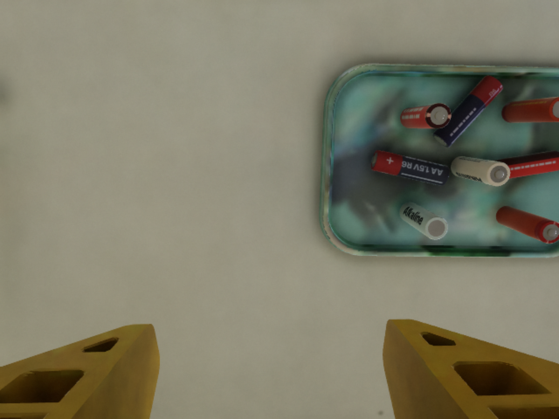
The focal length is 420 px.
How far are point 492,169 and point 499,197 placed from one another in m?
0.062

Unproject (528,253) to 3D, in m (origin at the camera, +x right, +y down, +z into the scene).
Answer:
(0.169, 0.030, 0.286)

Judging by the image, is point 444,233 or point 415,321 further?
point 444,233

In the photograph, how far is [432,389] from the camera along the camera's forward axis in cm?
7.0

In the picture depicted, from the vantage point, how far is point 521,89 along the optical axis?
27.1 centimetres

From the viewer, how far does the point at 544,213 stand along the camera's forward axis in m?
0.288

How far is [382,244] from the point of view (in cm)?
28.9

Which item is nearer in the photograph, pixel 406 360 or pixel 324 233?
pixel 406 360

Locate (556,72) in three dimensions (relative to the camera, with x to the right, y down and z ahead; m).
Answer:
(0.173, -0.085, 0.263)

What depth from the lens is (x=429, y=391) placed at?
0.072 m

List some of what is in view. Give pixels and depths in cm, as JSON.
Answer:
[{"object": "battery", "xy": [420, 214], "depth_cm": 25.1}]

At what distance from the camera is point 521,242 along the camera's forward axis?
0.291m

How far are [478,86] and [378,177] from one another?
8.2 cm

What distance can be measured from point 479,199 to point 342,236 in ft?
0.312

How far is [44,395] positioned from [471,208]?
274mm

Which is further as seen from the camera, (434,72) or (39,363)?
(434,72)

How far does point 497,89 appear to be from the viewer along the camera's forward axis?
259mm

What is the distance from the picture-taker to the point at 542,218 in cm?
24.5
